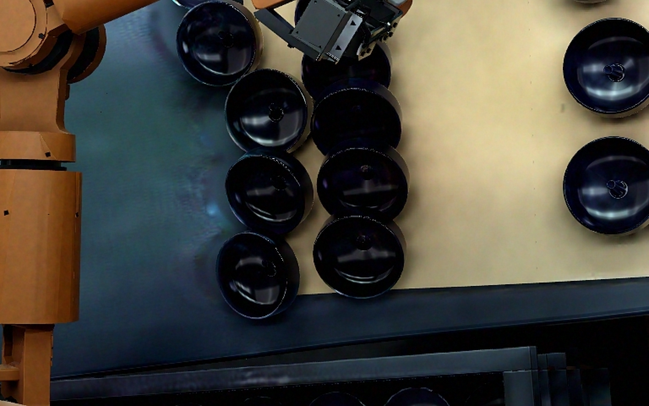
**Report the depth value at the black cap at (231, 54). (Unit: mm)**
1192

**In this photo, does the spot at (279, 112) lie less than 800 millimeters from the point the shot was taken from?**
No.

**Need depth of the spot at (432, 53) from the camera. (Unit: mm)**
1121

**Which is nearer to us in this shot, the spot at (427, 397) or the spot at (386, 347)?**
spot at (427, 397)

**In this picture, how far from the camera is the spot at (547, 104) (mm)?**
1078

